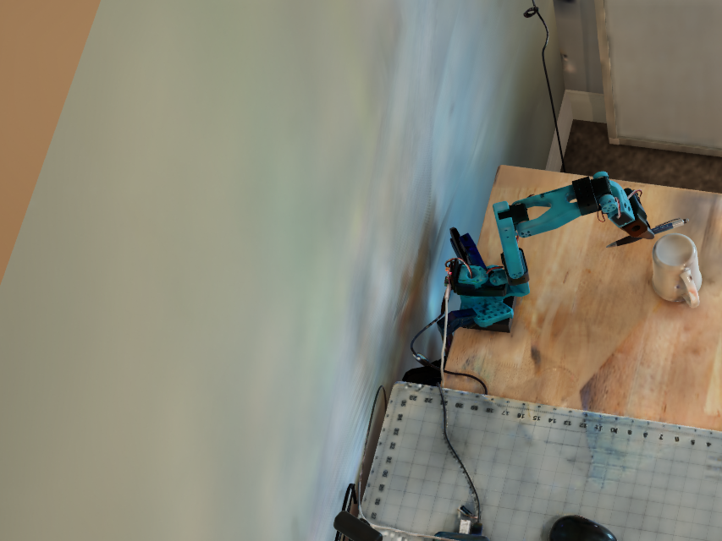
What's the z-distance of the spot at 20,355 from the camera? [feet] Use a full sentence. Looking through the camera, the spot at 20,355 is about 9.7 ft away.
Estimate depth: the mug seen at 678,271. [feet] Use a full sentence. The range from the camera to the mug seen at 678,271 is 14.7 ft.
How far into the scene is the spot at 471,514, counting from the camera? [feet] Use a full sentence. In camera coordinates, the spot at 471,514 has a depth of 14.4 ft.
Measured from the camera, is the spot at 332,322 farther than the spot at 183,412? Yep.
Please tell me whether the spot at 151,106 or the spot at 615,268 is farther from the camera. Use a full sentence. Of the spot at 151,106 and the spot at 615,268, the one sitting further away is the spot at 615,268.
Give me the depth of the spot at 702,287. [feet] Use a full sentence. The camera is separated from the spot at 702,287 by 14.9 ft.
